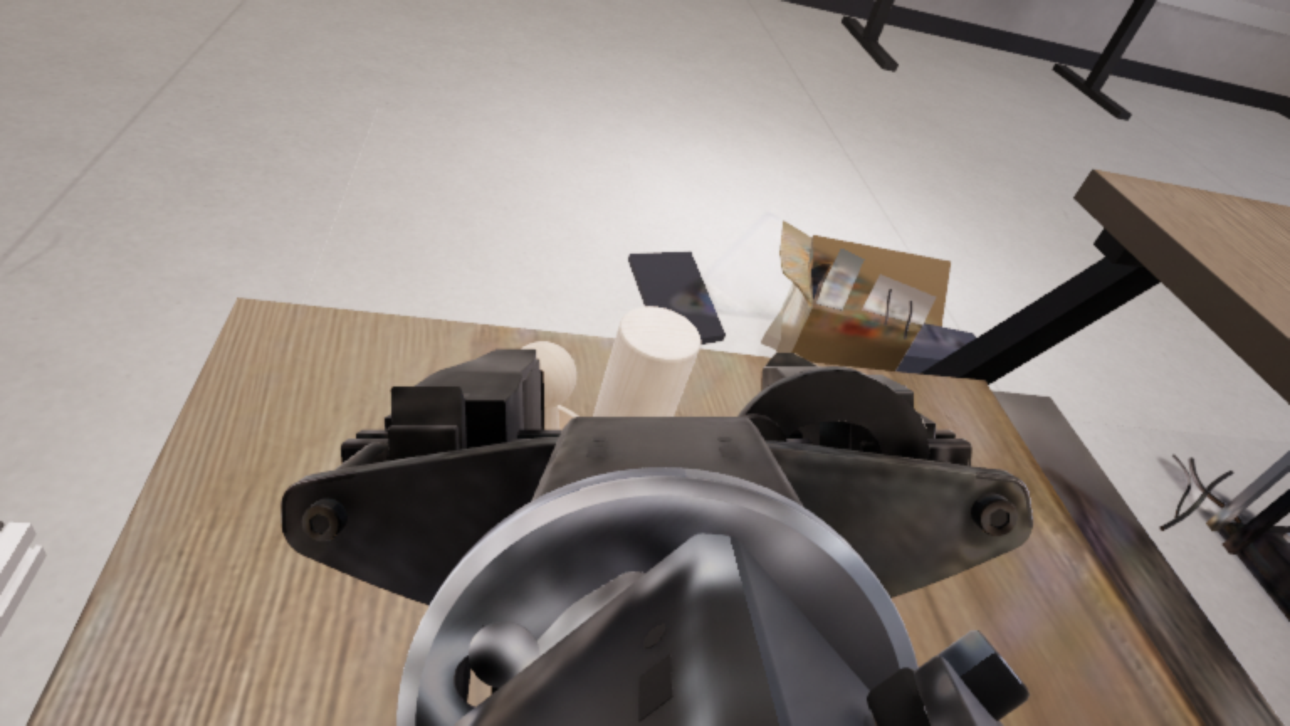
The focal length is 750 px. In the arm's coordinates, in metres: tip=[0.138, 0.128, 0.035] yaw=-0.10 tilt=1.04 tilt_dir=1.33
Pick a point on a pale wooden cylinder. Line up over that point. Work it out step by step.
Pale wooden cylinder: pixel (654, 341)
Spot straight below the gripper: (561, 684)
Gap right in the image ≈ 0.011 m
Gap up in the image ≈ 0.075 m
Image right, in the arm's axes = (cos(yaw), sin(yaw)) = (cos(-0.10), sin(-0.10)) = (0.995, -0.100)
Image up, in the arm's axes = (-sin(yaw), cos(yaw)) = (0.100, 0.995)
Move = gap right × image right + gap up × image up = 0.011 × (0.995, -0.100) + 0.075 × (0.100, 0.995) = (0.018, 0.074) m
Target = tip + move = (0.138, 0.128) + (0.018, 0.074) = (0.156, 0.202) m
Distance to move = √(0.018² + 0.074²) = 0.076 m
Lined up before moving (within 0.02 m)? 0.076 ≥ 0.02, so no
